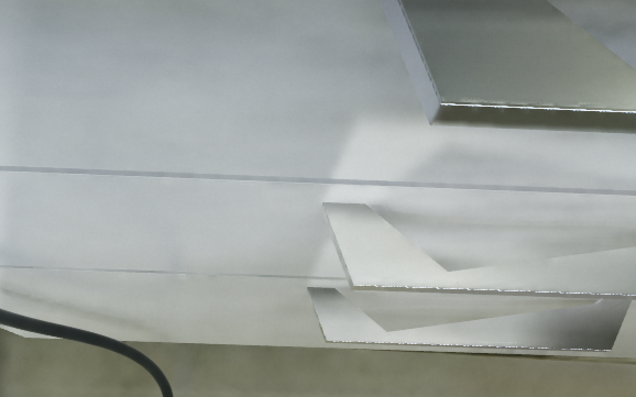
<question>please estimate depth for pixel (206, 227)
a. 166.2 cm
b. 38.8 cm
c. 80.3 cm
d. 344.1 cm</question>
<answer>b.</answer>
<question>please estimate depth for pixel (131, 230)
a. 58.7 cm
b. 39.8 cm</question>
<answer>b.</answer>
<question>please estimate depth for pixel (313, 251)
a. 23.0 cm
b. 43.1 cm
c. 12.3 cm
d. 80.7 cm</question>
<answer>b.</answer>
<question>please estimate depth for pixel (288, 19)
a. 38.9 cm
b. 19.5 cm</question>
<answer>b.</answer>
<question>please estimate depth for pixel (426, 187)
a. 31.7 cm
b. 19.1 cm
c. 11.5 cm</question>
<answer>a.</answer>
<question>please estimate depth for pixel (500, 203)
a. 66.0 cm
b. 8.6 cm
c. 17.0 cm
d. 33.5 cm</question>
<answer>d.</answer>
